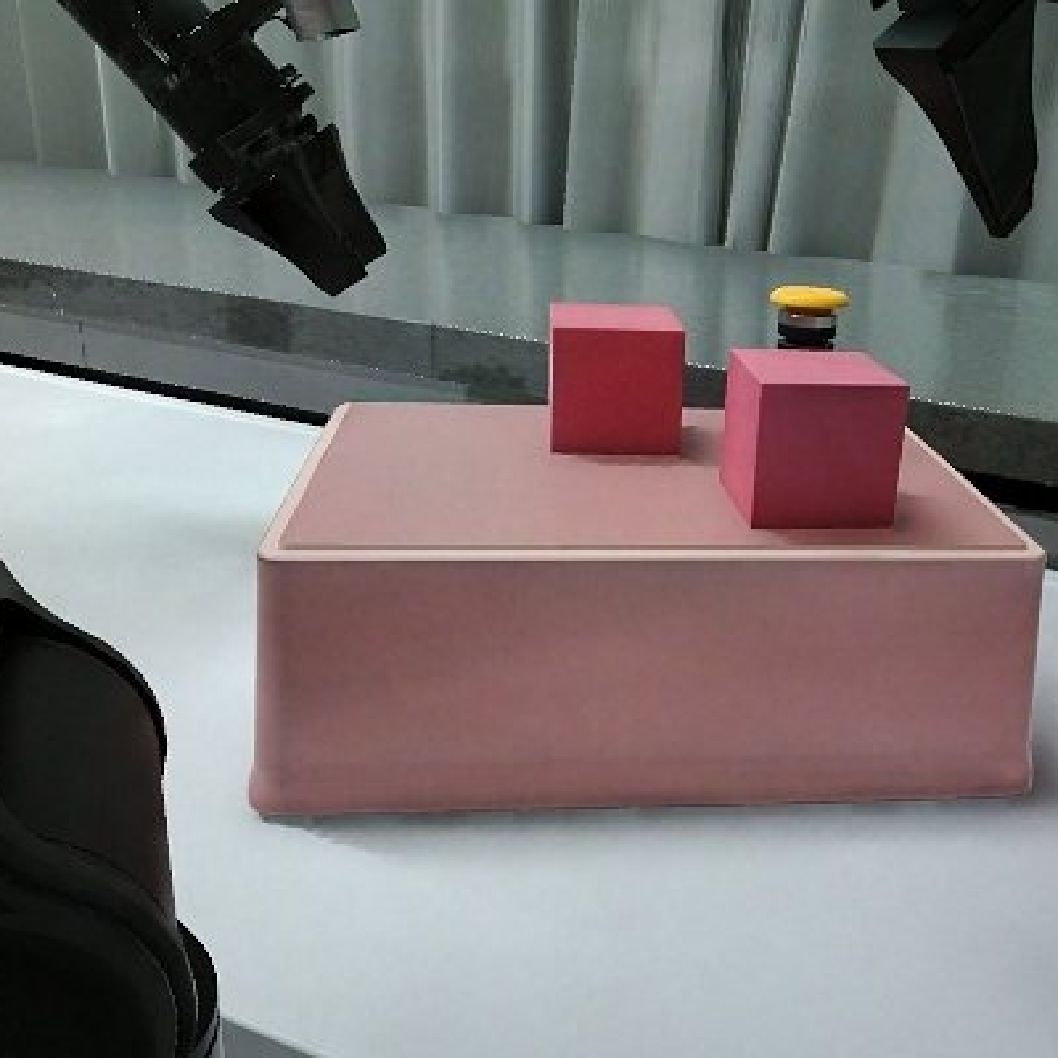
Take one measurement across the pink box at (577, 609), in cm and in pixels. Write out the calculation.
Actual span ~ 29.4 cm
Edge pixels: (257, 609), (1041, 609)
Span in pixels = 1041 - 257 = 784 px
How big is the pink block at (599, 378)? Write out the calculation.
Actual span ~ 6.1 cm
Edge pixels: (550, 378), (685, 378)
Span in pixels = 685 - 550 = 135 px
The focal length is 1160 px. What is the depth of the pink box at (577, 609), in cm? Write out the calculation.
Distance from the camera = focal length * actual span / span in pixels = 1160 * 29.4 / 784 = 43.5 cm
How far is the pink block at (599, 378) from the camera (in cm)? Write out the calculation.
Distance from the camera = focal length * actual span / span in pixels = 1160 * 6.1 / 135 = 52.4 cm
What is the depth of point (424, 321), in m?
0.834
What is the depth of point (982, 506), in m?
0.498
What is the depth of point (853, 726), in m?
0.458
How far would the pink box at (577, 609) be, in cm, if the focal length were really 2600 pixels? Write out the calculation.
Distance from the camera = focal length * actual span / span in pixels = 2600 * 29.4 / 784 = 97.5 cm
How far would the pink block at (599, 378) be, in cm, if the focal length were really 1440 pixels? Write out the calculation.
Distance from the camera = focal length * actual span / span in pixels = 1440 * 6.1 / 135 = 65.1 cm
